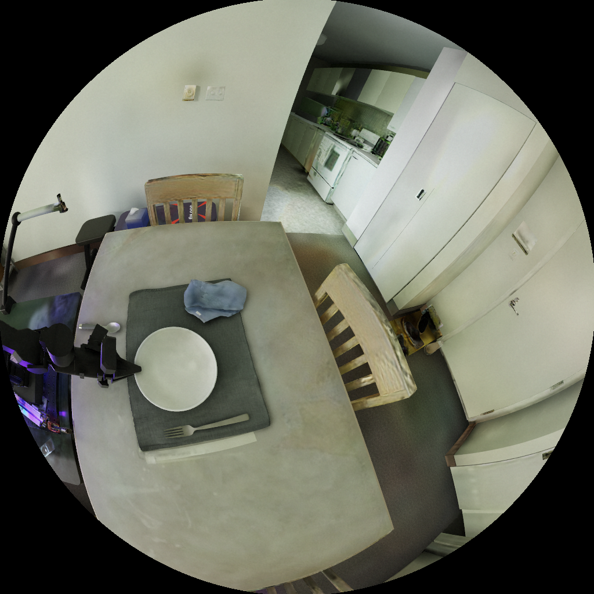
Could you estimate how far the white plate at <191, 366> is from the camera? Answer: 40.8 cm
For this image, determine the depth of the silver fork at <191, 430>. Answer: 34.4 cm
what depth is the wooden chair at <372, 340> at Answer: 53.2 cm
camera to the blue cloth napkin at <197, 296> longer than camera to the spot at <173, 387>? Answer: yes
How far is the white plate at <191, 366> located from the blue cloth napkin at <197, 296>? Answer: 18.3 cm
Not the pixel distance, the real one: how far is the silver fork at <191, 430> from the wooden chair at <372, 340>? Answer: 50.8 cm
Find the distance between the spot at <323, 246> and the camera. Answer: 207.6 cm
